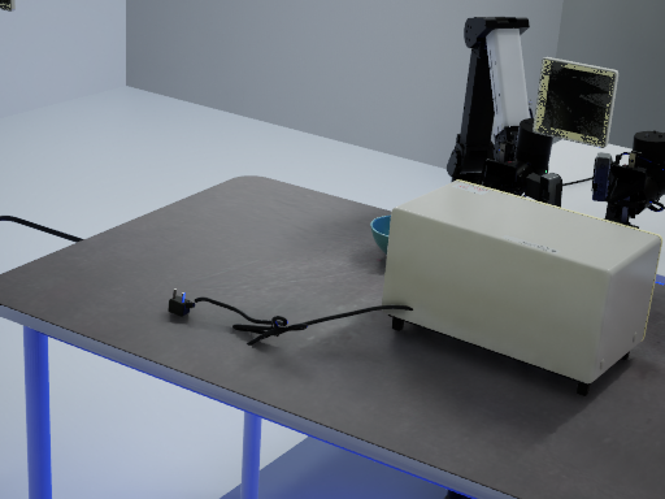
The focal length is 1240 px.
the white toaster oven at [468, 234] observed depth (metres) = 1.8
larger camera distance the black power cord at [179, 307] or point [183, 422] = point [183, 422]
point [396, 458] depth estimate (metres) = 1.6
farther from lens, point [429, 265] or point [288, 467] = point [288, 467]
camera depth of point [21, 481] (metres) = 2.8
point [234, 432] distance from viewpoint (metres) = 3.1
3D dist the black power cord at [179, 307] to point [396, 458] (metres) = 0.5
